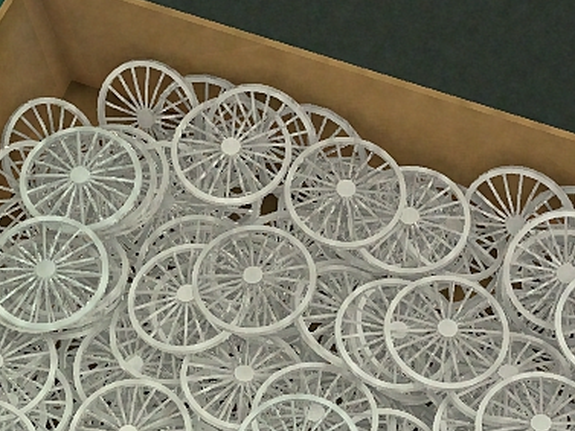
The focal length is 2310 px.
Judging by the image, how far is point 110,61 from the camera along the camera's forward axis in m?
1.032

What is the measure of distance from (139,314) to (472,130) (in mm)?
159

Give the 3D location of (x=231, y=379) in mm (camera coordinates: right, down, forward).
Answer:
(-23, 67, 939)

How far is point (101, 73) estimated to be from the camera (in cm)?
104.5

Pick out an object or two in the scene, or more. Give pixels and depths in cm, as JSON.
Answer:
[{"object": "white spoked wheel", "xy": [203, 279], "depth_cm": 95.8}, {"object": "loose cover", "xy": [49, 268], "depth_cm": 95.3}]

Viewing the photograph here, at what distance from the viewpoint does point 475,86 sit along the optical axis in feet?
6.320

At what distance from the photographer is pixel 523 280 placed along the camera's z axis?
0.951 metres

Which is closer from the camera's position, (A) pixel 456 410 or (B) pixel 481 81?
(A) pixel 456 410

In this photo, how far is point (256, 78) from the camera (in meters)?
0.997

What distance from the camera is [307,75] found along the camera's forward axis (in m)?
0.979

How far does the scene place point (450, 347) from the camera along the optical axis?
93.8 cm

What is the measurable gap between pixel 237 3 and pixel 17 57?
3.233ft

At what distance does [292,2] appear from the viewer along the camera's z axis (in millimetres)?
1976

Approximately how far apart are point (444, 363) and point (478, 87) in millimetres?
1001

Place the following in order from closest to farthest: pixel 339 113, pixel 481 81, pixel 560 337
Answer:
1. pixel 560 337
2. pixel 339 113
3. pixel 481 81

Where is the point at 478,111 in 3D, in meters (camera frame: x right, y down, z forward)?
(0.079, -0.043, 0.953)

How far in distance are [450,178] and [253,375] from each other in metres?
0.135

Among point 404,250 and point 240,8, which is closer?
point 404,250
